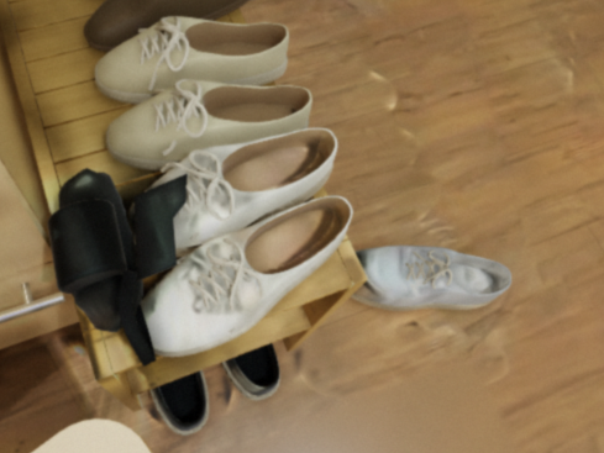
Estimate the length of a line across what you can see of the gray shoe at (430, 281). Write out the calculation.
Actual size ≈ 10.7 cm
Edges: (430, 247), (430, 307)
Size in pixels = 307 - 247 = 60 px
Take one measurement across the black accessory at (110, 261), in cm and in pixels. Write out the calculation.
Actual size ≈ 9.9 cm
Edges: (51, 252), (165, 270)
Size in pixels = √((165 - 51)² + (270 - 252)²) = 115 px
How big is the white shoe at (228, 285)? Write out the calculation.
Actual size ≈ 21.2 cm
Edges: (147, 326), (348, 226)
Size in pixels = √((348 - 147)² + (326 - 226)²) = 225 px
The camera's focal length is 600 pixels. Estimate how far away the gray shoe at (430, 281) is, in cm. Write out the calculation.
Distance from the camera = focal length · actual size / size in pixels = 600 · 10.7 / 60 = 107.0 cm
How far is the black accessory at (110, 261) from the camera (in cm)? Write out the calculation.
Distance from the camera = focal length · actual size / size in pixels = 600 · 9.9 / 115 = 51.7 cm
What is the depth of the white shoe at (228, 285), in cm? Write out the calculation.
Distance from the camera = focal length · actual size / size in pixels = 600 · 21.2 / 225 = 56.5 cm
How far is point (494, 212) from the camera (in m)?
1.159
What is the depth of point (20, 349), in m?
0.979
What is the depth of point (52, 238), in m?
0.522
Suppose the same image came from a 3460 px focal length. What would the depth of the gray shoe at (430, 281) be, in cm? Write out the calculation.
Distance from the camera = focal length · actual size / size in pixels = 3460 · 10.7 / 60 = 617.0 cm
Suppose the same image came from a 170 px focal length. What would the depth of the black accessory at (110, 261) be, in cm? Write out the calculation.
Distance from the camera = focal length · actual size / size in pixels = 170 · 9.9 / 115 = 14.6 cm
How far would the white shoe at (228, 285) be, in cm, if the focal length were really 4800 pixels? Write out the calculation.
Distance from the camera = focal length · actual size / size in pixels = 4800 · 21.2 / 225 = 452.3 cm
